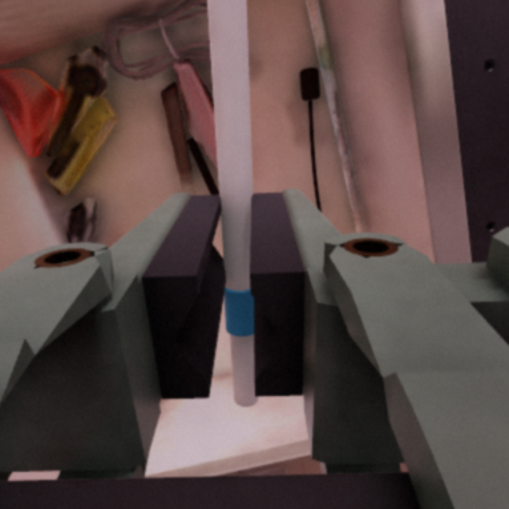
Distance the end effector must still advance to draw level with the coiled cable?
In the pointing direction, the distance still to close between the jaws and the coiled cable is 177mm.
Distance the end effector must still advance to draw level with the slim brown stick?
In the pointing direction, the distance still to close between the jaws and the slim brown stick is 179mm.
Distance the end effector must still advance to draw level with the yellow block?
In the pointing direction, the distance still to close between the jaws and the yellow block is 171mm.
Distance the end effector must still advance to draw level with the long thin rod at (346, 153)?
In the pointing direction, the distance still to close between the jaws and the long thin rod at (346, 153) is 176mm.
